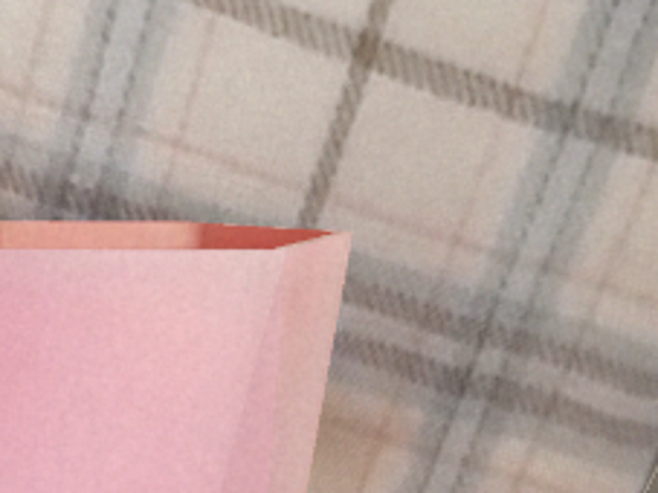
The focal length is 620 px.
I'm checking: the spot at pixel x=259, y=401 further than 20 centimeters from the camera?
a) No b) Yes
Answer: a) No
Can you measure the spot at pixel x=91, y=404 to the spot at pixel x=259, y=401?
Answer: 1.7 centimeters
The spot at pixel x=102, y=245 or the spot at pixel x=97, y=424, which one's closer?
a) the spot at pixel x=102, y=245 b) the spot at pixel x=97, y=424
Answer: b) the spot at pixel x=97, y=424
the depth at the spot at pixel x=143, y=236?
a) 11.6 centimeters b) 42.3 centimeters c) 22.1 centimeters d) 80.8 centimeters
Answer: a) 11.6 centimeters
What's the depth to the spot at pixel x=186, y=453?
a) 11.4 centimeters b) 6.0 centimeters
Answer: b) 6.0 centimeters
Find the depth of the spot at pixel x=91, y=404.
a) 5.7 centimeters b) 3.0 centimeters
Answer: a) 5.7 centimeters
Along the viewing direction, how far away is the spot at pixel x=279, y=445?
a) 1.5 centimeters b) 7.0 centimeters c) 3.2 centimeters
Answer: b) 7.0 centimeters
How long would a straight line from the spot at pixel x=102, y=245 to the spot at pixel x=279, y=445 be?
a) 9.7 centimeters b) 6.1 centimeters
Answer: b) 6.1 centimeters
